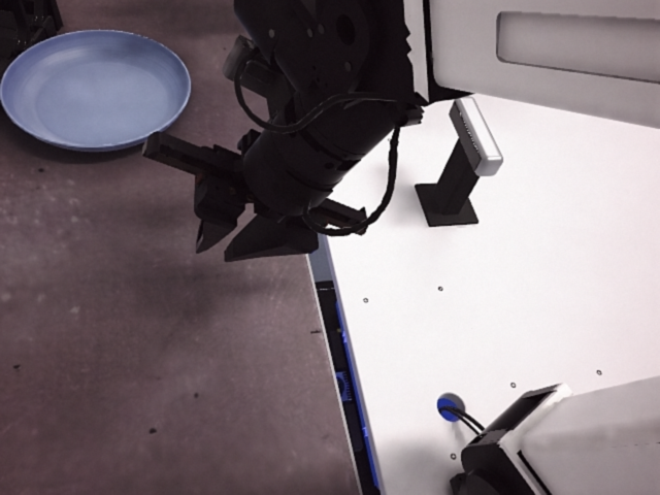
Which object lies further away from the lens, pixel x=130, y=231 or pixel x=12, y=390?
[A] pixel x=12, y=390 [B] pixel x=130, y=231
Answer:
B
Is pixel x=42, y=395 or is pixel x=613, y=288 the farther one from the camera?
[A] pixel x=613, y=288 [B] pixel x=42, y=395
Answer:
A
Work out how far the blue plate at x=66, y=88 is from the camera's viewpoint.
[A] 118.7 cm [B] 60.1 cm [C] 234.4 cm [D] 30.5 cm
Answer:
B
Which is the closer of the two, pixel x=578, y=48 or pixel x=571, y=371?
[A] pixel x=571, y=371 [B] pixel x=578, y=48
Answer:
B
